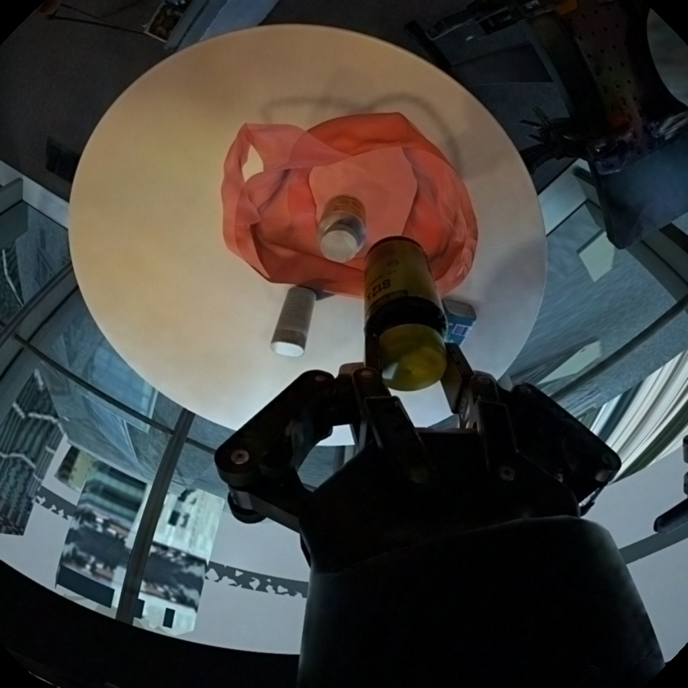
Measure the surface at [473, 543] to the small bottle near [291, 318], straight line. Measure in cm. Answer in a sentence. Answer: The actual distance between the surface at [473, 543] and the small bottle near [291, 318] is close to 39.5 cm.
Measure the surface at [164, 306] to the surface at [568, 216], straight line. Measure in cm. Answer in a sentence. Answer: The actual distance between the surface at [164, 306] and the surface at [568, 216] is close to 176.2 cm.
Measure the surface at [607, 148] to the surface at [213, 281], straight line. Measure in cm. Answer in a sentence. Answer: The actual distance between the surface at [607, 148] and the surface at [213, 281] is close to 59.3 cm.
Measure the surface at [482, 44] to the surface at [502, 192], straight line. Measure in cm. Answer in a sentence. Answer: The actual distance between the surface at [482, 44] and the surface at [502, 192] is close to 117.7 cm.
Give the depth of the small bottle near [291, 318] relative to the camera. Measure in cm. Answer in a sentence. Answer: The small bottle near [291, 318] lies at roughly 41.7 cm from the camera.
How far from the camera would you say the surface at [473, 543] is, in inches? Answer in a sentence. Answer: The range from the camera to the surface at [473, 543] is 1.5 in.
